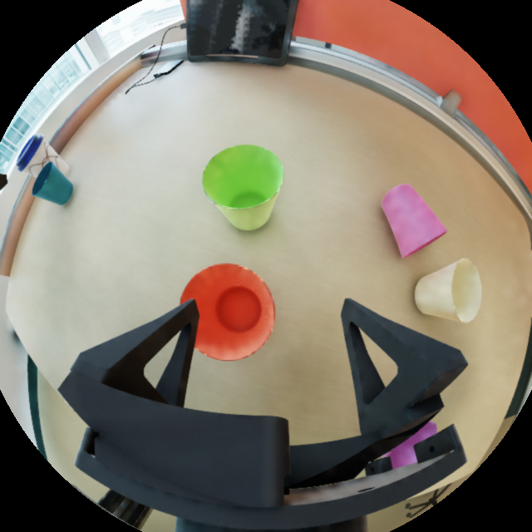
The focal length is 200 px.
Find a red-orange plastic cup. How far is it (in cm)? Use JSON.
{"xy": [226, 290], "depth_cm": 23.0}
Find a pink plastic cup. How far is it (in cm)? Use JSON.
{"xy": [421, 229], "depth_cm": 18.7}
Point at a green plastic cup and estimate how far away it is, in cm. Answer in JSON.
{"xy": [256, 178], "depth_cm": 22.5}
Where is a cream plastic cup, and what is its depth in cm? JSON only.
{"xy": [443, 291], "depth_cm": 16.7}
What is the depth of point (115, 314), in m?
0.231
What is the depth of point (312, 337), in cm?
22.8
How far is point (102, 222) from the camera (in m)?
0.257
